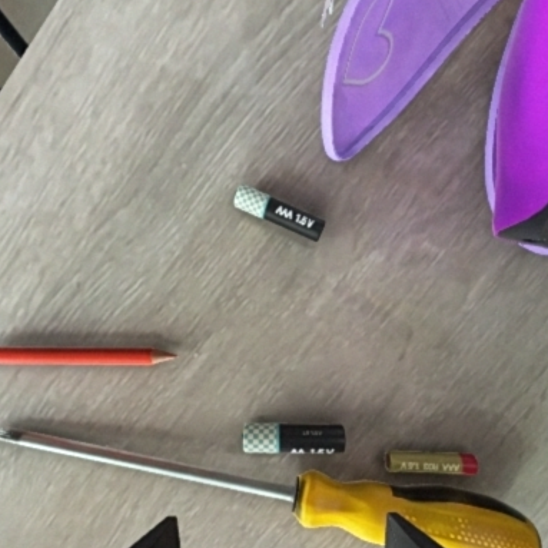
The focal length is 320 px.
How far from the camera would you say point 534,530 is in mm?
110

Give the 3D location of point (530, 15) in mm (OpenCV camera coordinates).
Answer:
(78, -69, 121)

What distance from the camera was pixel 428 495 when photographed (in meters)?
0.118

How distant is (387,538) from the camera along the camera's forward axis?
0.077 metres

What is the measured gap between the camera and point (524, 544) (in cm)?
10.4

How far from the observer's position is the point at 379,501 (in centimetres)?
11.6

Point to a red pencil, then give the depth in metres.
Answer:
[126, 358], 0.148 metres

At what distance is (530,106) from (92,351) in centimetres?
19.3

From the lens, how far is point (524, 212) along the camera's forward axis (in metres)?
0.113

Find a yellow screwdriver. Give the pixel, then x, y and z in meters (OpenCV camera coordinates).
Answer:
(495, 532), at (0.094, 0.113, 0.105)

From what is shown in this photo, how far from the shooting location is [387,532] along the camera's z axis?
3.04 inches

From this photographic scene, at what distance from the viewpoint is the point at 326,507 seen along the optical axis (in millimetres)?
116

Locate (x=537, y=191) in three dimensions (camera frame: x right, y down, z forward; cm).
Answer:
(8.1, -1.8, 10.8)
